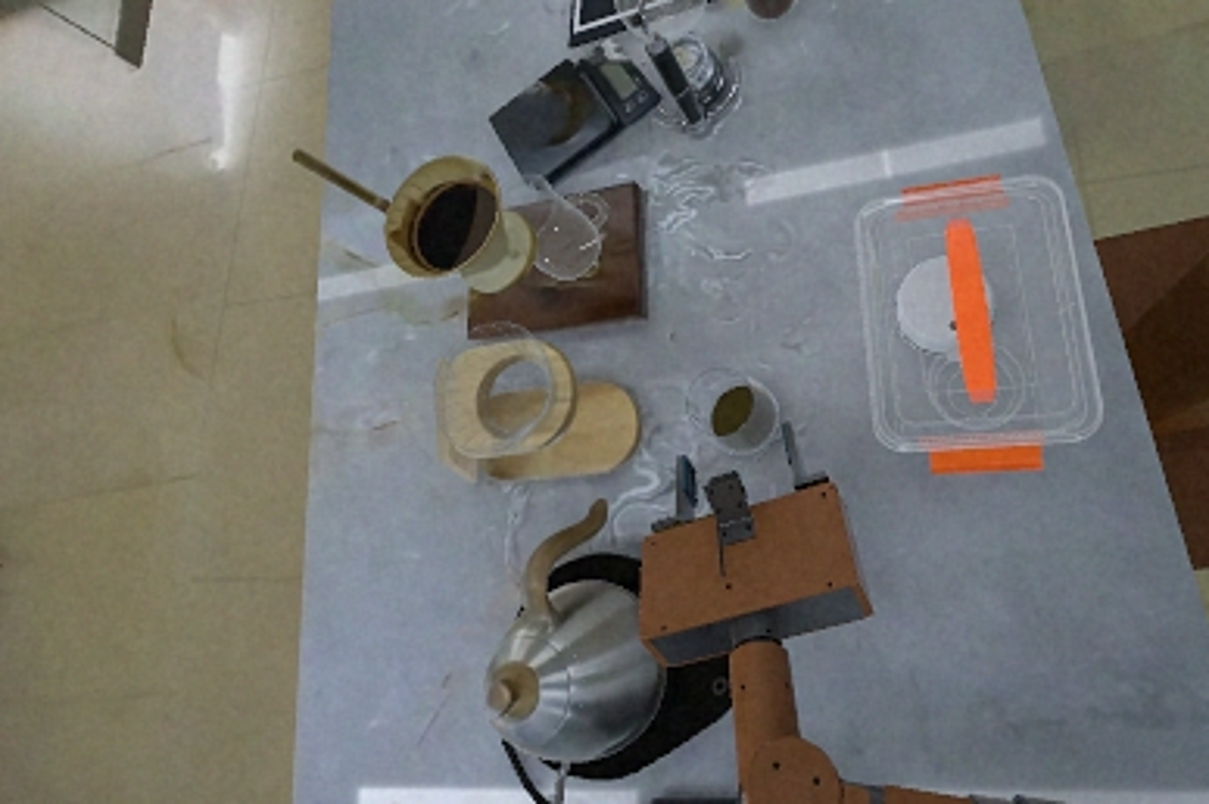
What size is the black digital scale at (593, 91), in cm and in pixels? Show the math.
True size ≈ 19.0 cm
Edge pixels: (511, 160), (635, 65)
Size in the image = √((635 − 511)² + (160 − 65)²) = 156 px
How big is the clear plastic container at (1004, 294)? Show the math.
True size ≈ 21.1 cm
Edge pixels: (965, 184), (990, 448)
Size in the image = √((990 − 965)² + (448 − 184)²) = 265 px
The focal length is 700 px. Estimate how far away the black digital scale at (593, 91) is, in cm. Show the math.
Depth = focal length × true size / size in the image = 700 × 19.0 / 156 = 85.3 cm
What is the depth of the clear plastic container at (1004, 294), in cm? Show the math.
Depth = focal length × true size / size in the image = 700 × 21.1 / 265 = 55.7 cm
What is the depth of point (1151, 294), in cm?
119.5
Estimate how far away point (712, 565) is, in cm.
51.0
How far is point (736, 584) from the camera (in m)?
0.490
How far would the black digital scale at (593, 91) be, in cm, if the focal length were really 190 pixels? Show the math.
Depth = focal length × true size / size in the image = 190 × 19.0 / 156 = 23.1 cm
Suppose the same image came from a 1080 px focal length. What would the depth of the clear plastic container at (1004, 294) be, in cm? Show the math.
Depth = focal length × true size / size in the image = 1080 × 21.1 / 265 = 86.0 cm
